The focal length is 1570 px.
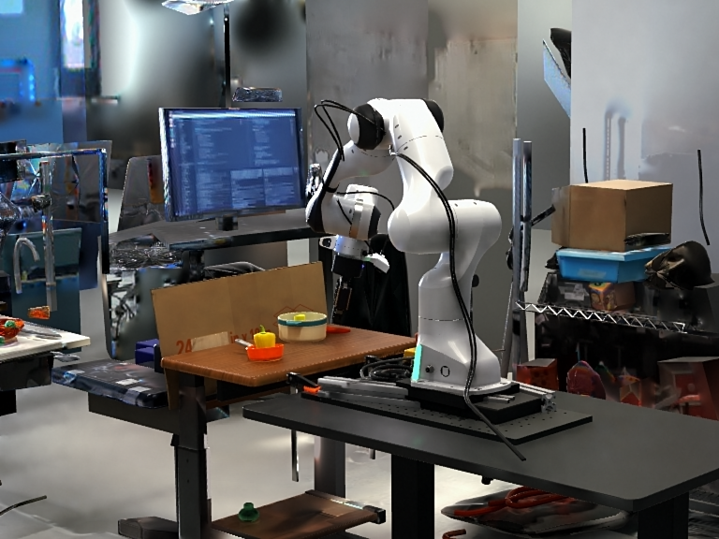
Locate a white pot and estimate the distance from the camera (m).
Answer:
(311, 325), 3.873 m

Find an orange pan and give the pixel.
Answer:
(253,351)

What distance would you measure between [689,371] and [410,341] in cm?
73.9

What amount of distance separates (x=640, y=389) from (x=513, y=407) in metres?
1.007

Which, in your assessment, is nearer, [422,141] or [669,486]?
[669,486]

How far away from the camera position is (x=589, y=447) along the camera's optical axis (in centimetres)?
306.4

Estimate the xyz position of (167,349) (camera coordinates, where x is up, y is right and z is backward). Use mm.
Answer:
(-192, -461, -3758)

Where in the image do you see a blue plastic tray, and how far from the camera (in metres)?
[578,261], 4.204 metres

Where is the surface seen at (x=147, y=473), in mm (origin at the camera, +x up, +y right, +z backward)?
(-643, -666, -4932)

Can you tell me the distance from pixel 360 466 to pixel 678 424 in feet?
6.230

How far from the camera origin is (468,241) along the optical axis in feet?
10.845

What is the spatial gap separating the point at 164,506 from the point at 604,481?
2050mm

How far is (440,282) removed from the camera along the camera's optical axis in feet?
10.835

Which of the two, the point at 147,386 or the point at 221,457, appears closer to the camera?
the point at 147,386

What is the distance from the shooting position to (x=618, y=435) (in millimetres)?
3153

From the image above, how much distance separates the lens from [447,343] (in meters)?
3.298

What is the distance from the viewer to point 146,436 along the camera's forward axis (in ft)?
17.673

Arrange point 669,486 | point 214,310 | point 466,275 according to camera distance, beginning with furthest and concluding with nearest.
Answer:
1. point 214,310
2. point 466,275
3. point 669,486

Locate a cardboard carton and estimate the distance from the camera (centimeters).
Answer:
(579, 222), 425.2 centimeters

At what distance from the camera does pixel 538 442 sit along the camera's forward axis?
3109mm

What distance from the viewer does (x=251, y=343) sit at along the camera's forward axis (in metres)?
3.878
